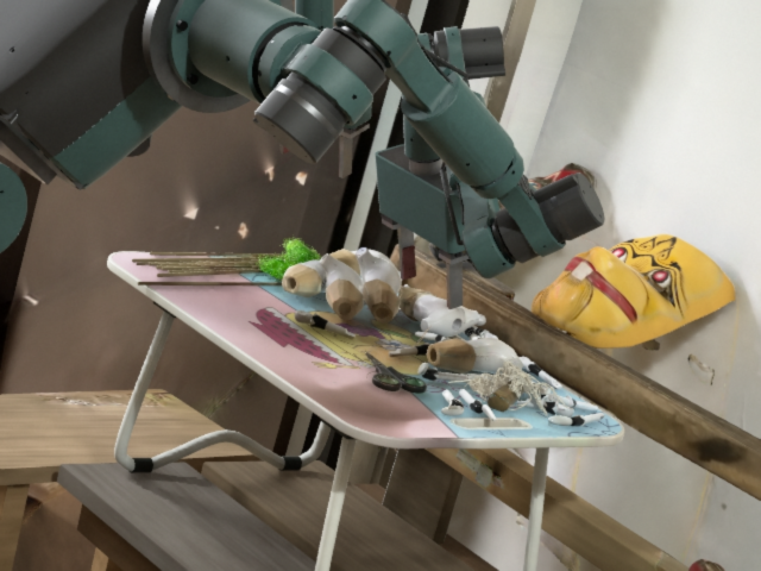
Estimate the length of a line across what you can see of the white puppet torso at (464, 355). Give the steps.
Real span ~ 10.7 cm
Edges: (427, 355), (517, 355)
Apparent span = 517 - 427 = 90 px
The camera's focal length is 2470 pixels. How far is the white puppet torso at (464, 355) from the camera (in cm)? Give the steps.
Distance = focal length * real span / apparent span = 2470 * 10.7 / 90 = 293.7 cm
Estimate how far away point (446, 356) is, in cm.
283.8
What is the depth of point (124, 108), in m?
2.475
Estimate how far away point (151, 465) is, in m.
3.069
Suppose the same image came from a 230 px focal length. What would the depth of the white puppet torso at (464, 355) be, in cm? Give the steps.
Distance = focal length * real span / apparent span = 230 * 10.7 / 90 = 27.3 cm
